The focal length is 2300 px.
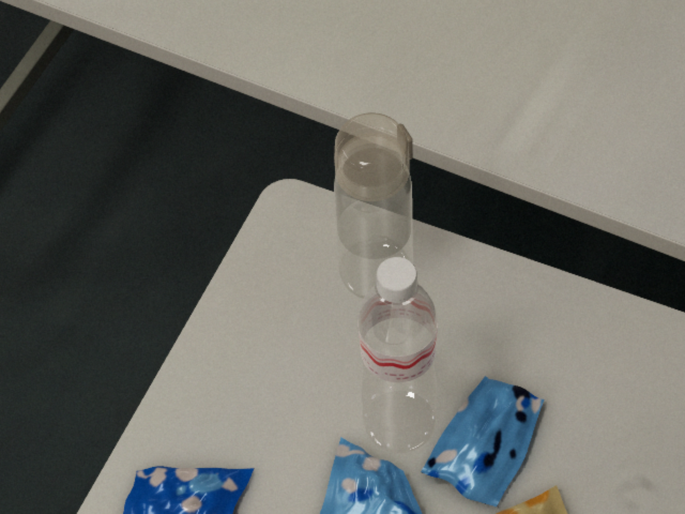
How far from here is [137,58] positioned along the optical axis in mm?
3069

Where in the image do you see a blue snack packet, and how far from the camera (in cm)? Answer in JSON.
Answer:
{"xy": [467, 458], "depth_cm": 186.4}

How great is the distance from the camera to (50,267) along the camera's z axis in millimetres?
2893

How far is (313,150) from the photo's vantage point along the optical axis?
9.770 feet

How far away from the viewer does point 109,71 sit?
305.9 cm

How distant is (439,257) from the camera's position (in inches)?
78.46

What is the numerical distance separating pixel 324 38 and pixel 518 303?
33.6cm

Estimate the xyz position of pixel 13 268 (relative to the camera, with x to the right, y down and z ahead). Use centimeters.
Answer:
(-41.4, 1.4, 289.4)

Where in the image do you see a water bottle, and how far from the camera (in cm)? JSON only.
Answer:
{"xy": [387, 408], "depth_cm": 182.6}

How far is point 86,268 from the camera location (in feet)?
9.485

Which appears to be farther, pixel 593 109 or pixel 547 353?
pixel 593 109

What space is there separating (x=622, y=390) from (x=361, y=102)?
373 mm

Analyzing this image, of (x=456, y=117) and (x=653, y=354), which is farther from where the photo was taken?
(x=456, y=117)

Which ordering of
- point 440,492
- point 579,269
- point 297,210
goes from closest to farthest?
point 440,492
point 297,210
point 579,269

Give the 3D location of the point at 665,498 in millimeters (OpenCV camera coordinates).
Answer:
(261, 195, 1861)

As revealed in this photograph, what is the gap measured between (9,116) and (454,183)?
1.871 feet

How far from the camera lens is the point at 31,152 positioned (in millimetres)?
2991

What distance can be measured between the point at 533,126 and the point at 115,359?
2.985ft

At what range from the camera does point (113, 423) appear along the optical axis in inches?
109.02
